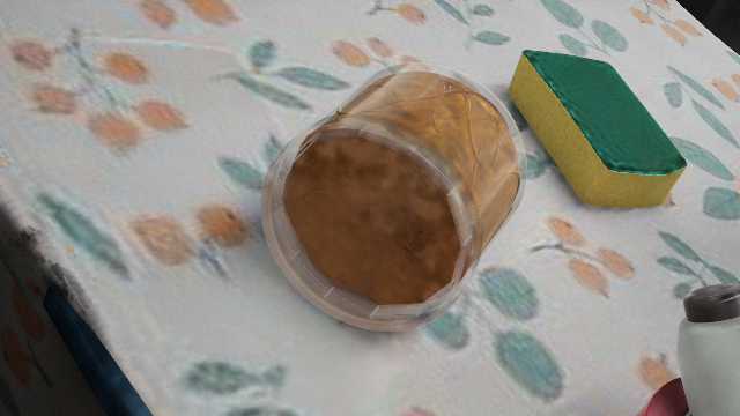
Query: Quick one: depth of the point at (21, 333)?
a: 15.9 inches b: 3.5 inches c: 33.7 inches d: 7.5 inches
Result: a
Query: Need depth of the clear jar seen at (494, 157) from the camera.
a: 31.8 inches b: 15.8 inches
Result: b
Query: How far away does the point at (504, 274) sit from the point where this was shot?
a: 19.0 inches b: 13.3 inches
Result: a
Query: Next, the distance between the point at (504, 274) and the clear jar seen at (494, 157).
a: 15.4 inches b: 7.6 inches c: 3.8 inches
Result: c
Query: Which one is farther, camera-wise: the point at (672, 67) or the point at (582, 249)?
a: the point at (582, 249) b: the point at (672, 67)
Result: b
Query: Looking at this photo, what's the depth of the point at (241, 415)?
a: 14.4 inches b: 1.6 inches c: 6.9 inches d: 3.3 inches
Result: a
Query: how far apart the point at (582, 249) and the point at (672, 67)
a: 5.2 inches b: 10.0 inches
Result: b
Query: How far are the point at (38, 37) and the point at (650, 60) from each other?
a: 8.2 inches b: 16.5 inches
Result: b
